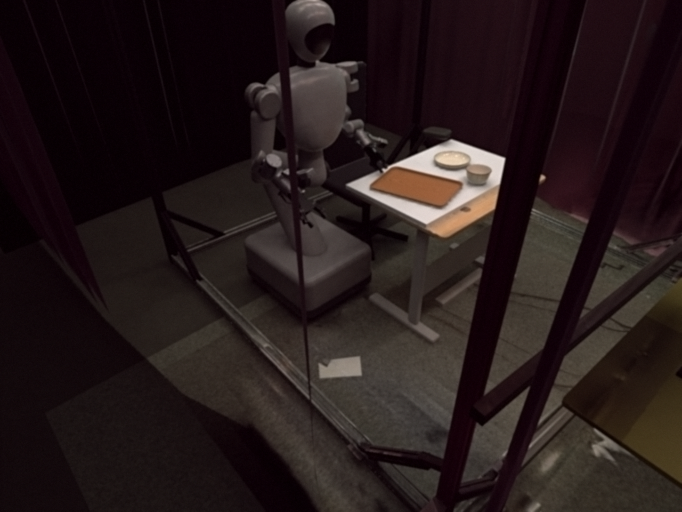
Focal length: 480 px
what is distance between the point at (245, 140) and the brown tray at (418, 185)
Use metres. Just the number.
2.12

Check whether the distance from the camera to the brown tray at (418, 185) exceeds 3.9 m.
No

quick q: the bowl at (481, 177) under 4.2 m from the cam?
Yes

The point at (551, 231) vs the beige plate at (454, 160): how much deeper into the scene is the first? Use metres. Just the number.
0.65

